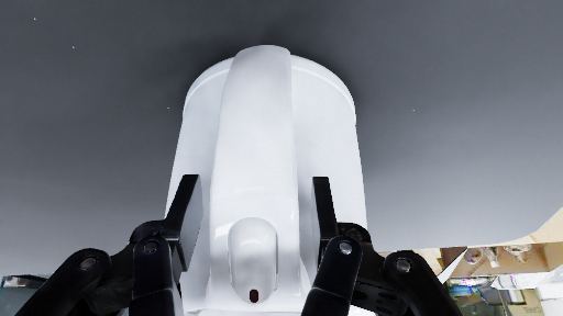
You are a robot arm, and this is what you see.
Is the point at <73, 15> in excess of 10cm from the lens?
[A] Yes
[B] No
A
is the point at <334, 127> nearer to camera compared to the point at <375, 169>
[A] No
[B] Yes
B
Please report the distance between the lens and the point at <451, 313>.
[A] 14cm
[B] 22cm
[C] 34cm
[D] 9cm
D
how far past the point at <233, 210> is the point at <63, 11>, depth-wise
[A] 4cm
[B] 9cm
B
What depth would a depth sensor at the camera report for the point at <359, 256>?
[A] 11cm
[B] 19cm
A
Tell me the distance between the point at <63, 11> and the point at <451, 313>.
[A] 24cm
[B] 86cm
[C] 161cm
[D] 46cm
A
What is the Euclidean distance between the point at <359, 256> and the point at <73, 15>?
[A] 37cm
[B] 21cm
[C] 64cm
B
Distance of the point at <334, 127> relative to the point at <375, 169>?
[A] 24cm
[B] 16cm
B
